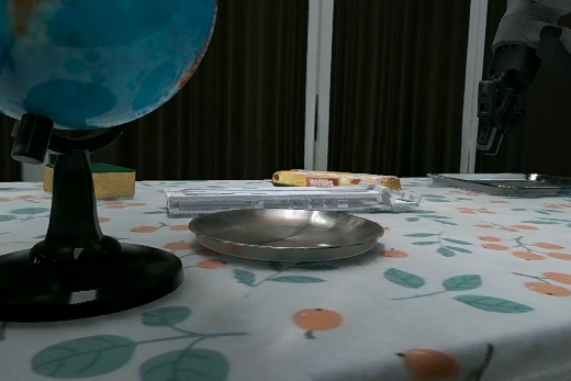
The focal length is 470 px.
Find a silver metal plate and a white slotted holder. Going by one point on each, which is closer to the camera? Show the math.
Silver metal plate: at (329, 232), depth ~ 37.8 cm
White slotted holder: at (343, 202), depth ~ 48.8 cm
Comparison: 37.8 < 48.8
Closer: silver metal plate
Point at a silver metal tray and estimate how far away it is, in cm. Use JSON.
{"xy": [519, 185], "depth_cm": 81.7}
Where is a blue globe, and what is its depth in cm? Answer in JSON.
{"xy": [53, 36], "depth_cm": 17.6}
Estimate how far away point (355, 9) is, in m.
1.004
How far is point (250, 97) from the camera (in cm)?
95.2
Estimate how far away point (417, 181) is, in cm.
84.8
